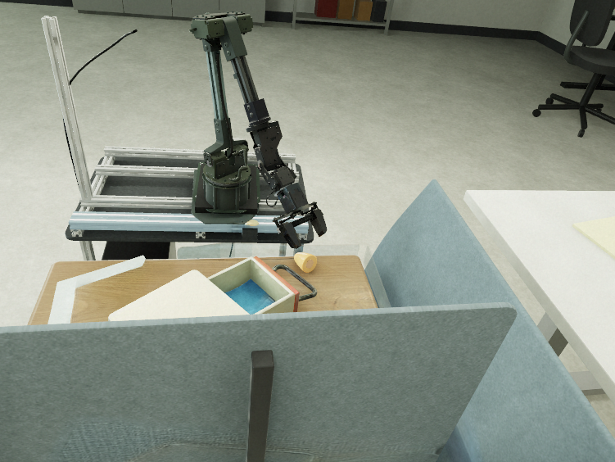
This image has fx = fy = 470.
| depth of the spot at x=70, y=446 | 0.507 metres. |
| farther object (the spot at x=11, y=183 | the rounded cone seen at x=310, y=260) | The spot at x=11, y=183. |
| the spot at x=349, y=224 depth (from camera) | 2.179 metres. |
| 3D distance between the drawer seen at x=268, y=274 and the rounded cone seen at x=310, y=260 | 0.147 metres. |
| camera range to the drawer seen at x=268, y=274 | 0.763 metres. |
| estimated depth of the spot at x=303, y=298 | 0.785 metres. |
